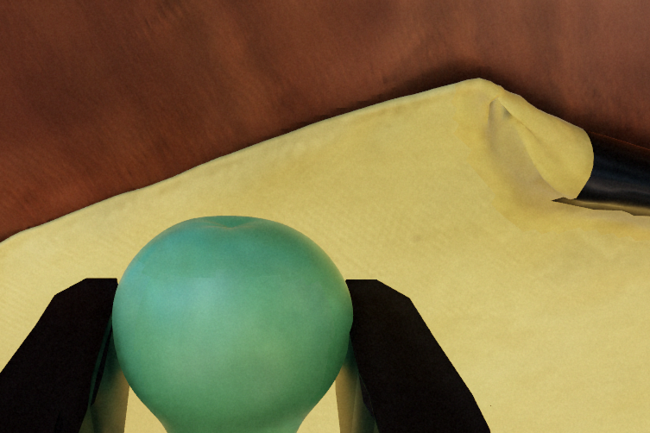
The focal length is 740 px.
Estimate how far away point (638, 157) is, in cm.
15.0
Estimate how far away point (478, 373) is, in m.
0.217
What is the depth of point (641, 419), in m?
0.230
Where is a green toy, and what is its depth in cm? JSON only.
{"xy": [233, 364], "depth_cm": 11.0}
